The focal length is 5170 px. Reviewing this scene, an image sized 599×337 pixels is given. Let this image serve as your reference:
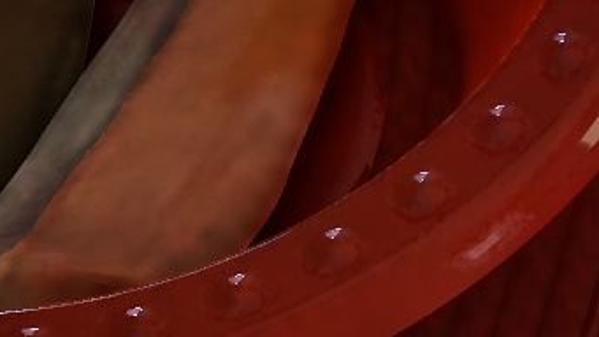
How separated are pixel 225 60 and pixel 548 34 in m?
0.066

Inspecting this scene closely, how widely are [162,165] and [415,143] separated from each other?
0.099 feet

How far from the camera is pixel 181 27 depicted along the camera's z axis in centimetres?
57.5

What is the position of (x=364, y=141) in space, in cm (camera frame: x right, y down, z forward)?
(0.7, -0.3, 57.4)

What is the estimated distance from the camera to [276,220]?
56.9 centimetres

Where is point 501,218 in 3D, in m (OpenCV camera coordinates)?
(0.020, 0.005, 0.504)

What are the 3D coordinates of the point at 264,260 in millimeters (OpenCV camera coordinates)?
(-3, 9, 503)

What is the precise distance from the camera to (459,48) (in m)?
0.578

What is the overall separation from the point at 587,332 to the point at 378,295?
0.189 ft

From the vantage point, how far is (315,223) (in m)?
0.505

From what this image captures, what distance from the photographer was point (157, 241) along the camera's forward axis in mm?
555

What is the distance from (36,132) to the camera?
574mm

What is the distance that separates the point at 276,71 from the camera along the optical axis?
0.568m

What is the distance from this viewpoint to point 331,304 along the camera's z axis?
0.500 m

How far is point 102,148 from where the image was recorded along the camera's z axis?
0.564 meters

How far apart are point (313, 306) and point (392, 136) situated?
0.252 ft

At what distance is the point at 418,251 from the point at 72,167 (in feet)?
0.234
